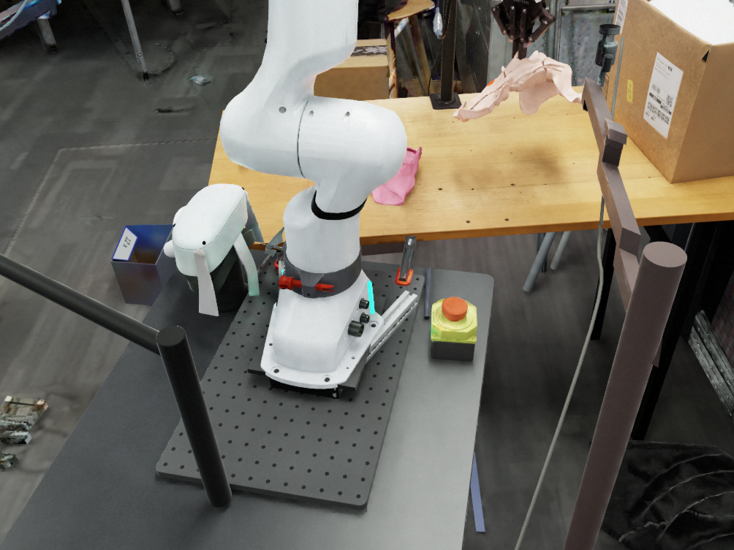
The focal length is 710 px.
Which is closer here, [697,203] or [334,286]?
[334,286]

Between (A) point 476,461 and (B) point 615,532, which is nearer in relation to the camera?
(B) point 615,532

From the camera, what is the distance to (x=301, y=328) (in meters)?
1.040

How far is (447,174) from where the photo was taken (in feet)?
5.216

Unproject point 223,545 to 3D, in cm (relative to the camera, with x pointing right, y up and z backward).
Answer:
(-18.7, -35.2, -91.9)

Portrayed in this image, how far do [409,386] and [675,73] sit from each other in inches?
34.22

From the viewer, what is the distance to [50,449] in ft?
7.018

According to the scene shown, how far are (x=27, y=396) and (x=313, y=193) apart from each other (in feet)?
5.708

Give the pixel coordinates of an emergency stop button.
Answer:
[460, 318]

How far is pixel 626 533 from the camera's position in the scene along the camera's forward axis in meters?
1.821

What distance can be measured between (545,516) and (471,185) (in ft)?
3.126

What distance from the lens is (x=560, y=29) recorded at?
2.258 metres

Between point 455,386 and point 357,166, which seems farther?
point 455,386

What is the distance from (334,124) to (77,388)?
1789 millimetres

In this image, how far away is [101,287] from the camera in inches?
106.51

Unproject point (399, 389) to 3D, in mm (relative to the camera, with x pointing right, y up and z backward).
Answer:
(51, -179, -1101)

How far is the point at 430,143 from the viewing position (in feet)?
5.562

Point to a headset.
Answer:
[208, 254]

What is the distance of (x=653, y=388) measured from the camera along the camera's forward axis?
75.08 inches
